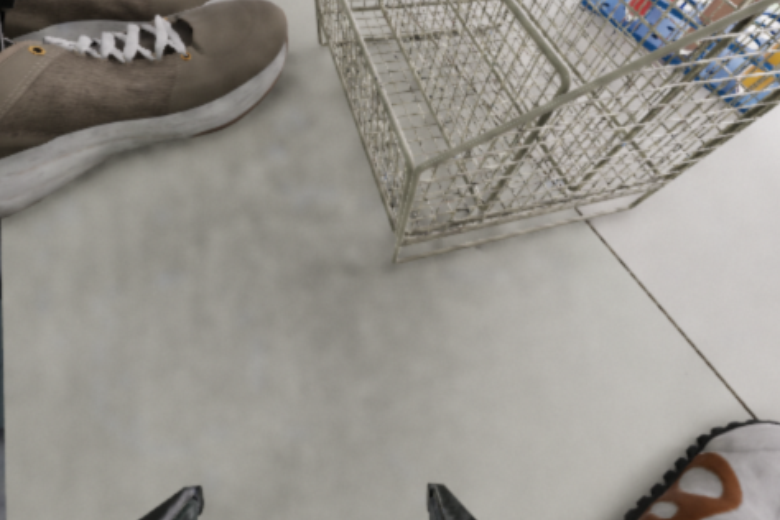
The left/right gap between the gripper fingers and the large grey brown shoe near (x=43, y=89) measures seven inches to the left.
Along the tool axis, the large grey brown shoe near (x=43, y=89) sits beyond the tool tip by seven inches.
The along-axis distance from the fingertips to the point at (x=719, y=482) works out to three inches.
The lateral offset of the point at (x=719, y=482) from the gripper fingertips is seven inches to the right.
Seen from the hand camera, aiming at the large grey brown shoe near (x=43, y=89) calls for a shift up.
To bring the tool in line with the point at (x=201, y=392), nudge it left.
